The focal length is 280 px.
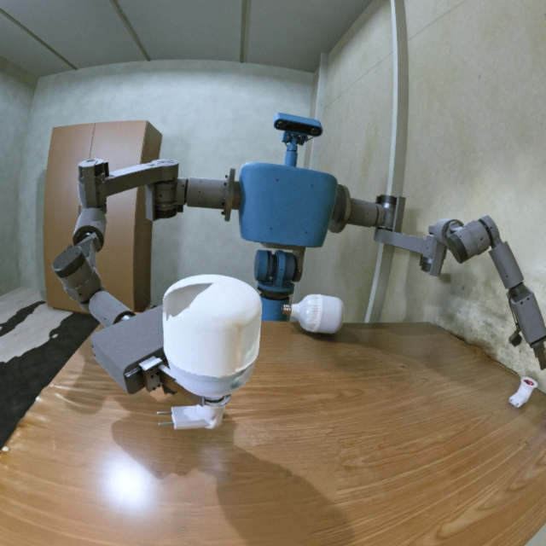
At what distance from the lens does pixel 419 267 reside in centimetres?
94.4

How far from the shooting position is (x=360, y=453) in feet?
0.990

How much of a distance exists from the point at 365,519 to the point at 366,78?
188.1 cm

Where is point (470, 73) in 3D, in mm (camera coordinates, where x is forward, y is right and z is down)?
(599, 670, -676)

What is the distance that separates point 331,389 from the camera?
0.452 meters

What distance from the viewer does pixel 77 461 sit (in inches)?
8.35

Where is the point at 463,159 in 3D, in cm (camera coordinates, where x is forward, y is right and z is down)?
(70.8, 62.4, -37.0)

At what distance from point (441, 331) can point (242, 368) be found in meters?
0.783

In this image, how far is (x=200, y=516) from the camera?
0.633 feet

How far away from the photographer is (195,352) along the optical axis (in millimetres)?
217

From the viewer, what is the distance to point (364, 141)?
4.560ft

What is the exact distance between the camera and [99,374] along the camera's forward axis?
38.4 centimetres

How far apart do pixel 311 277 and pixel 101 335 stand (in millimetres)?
1925

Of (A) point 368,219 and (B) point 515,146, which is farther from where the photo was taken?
(A) point 368,219

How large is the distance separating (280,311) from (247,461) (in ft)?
2.054

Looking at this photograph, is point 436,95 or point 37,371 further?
point 37,371

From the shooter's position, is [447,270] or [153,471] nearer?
[153,471]
